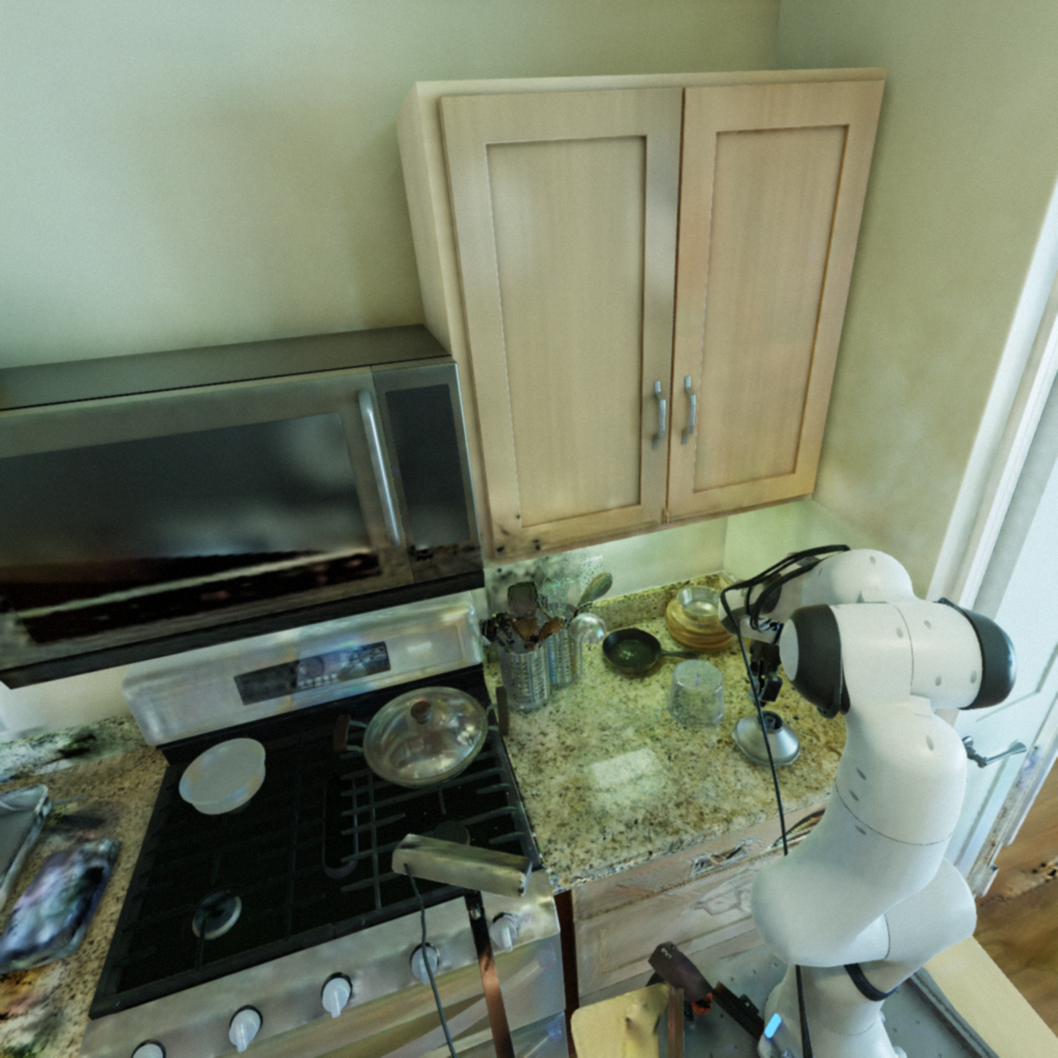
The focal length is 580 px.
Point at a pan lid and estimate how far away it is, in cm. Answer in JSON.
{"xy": [417, 755], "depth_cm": 119.3}
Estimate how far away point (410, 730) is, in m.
1.241
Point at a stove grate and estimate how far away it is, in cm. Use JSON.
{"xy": [107, 992], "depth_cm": 94.5}
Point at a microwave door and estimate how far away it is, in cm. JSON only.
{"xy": [298, 450], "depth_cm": 84.8}
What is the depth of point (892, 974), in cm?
69.0
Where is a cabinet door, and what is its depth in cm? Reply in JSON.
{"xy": [754, 338], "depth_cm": 107.3}
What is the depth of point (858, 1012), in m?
0.717
